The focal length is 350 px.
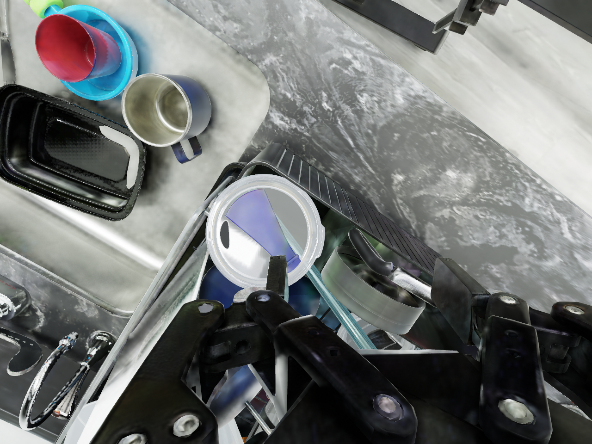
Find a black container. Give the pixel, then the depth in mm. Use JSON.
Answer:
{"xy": [32, 149], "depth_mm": 574}

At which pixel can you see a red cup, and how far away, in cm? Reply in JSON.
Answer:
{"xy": [69, 37], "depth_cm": 47.8}

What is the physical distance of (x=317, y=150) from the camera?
1.336ft

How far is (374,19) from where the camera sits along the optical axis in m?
1.009

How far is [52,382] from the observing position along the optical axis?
1.633ft

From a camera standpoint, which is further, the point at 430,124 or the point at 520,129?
the point at 520,129

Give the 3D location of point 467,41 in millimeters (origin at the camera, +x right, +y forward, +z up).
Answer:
(553, 1126, 581)

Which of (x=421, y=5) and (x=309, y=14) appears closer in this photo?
(x=309, y=14)

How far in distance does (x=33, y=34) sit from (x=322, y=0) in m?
0.867

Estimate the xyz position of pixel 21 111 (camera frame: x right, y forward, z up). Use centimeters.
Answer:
(-41.8, 53.4, 16.8)

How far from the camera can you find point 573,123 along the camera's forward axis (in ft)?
3.931

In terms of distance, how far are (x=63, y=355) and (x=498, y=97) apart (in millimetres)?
1375

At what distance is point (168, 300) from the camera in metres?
0.389

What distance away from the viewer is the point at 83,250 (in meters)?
0.571

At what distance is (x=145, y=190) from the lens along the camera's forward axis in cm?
58.9

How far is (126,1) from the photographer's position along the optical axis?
0.489 m

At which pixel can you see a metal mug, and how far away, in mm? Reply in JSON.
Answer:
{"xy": [163, 106], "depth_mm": 524}

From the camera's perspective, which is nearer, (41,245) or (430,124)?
(430,124)

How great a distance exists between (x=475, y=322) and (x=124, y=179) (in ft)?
1.929

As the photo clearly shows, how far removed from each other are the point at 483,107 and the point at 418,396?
4.399 ft
